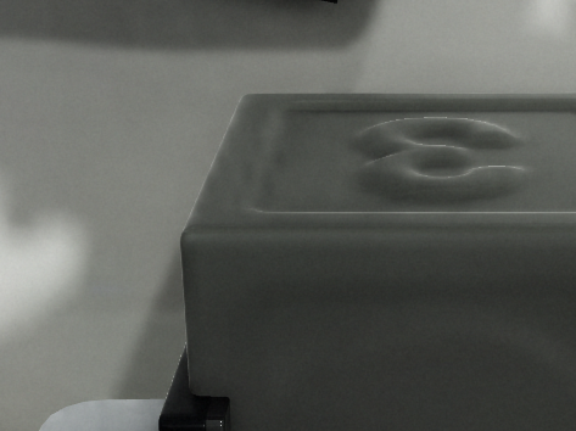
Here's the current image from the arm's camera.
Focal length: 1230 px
Prompt: What's the camera depth reading for the spot at pixel <521, 90>? Give it in cm.
Response: 23.2

Prompt: I need the actual distance from the spot at pixel <324, 106> to the spot at pixel <9, 223>, not the on-screen one. Give it in cm.
Response: 10.7

Prompt: Estimate the camera's range to the spot at pixel <9, 223>. Give it in cm.
Response: 25.1

